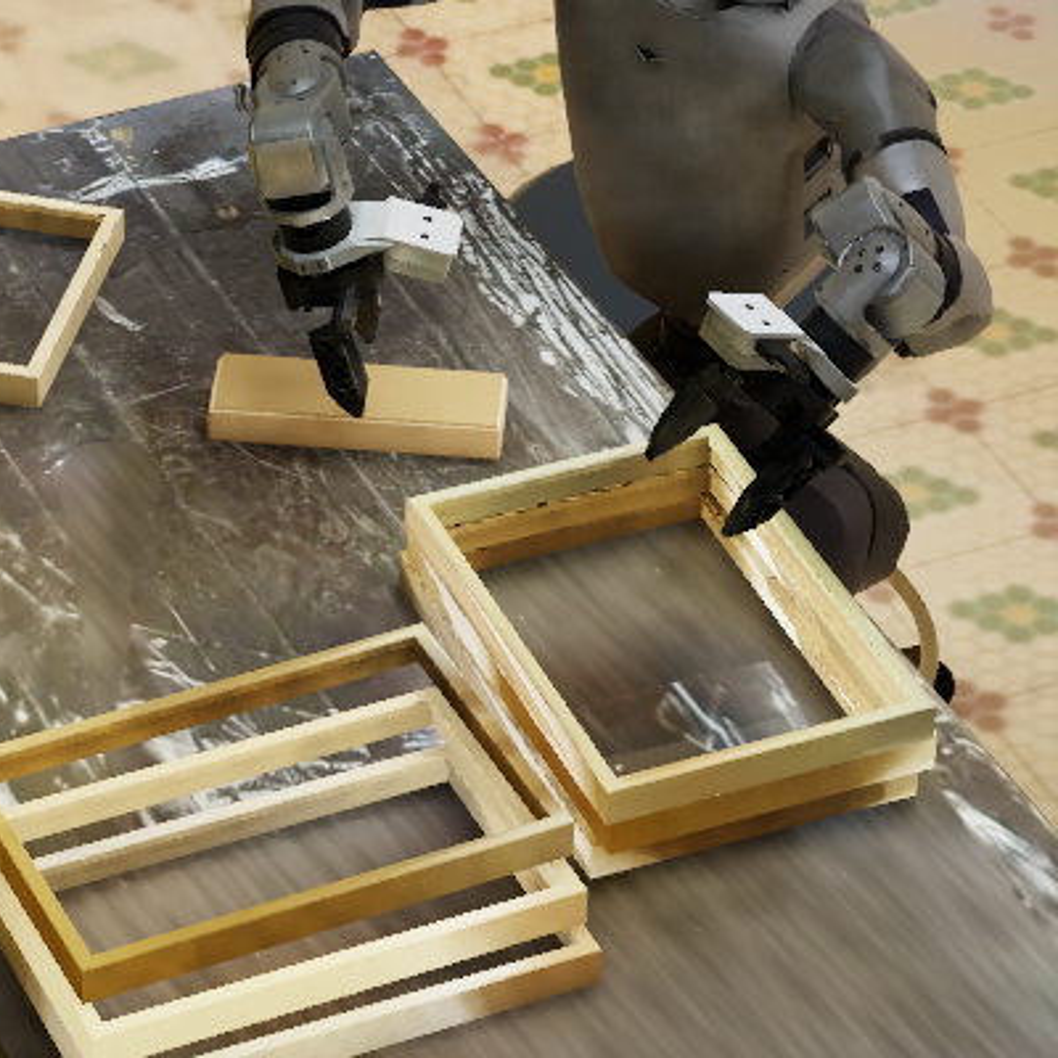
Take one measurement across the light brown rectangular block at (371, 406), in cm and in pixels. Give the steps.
Physical span ≈ 19.6 cm
Endpoints: (211, 396), (504, 415)
Span in pixels = √((504 − 211)² + (415 − 396)²) = 294 px
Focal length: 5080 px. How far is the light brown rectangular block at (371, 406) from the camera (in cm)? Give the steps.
Distance from the camera = focal length × physical span ÷ span in pixels = 5080 × 19.6 ÷ 294 = 338.7 cm
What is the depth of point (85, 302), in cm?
351.0
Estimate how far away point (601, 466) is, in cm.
325.3
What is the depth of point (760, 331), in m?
3.033
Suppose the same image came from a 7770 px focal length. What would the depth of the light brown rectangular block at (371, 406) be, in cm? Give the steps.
Distance from the camera = focal length × physical span ÷ span in pixels = 7770 × 19.6 ÷ 294 = 518.0 cm
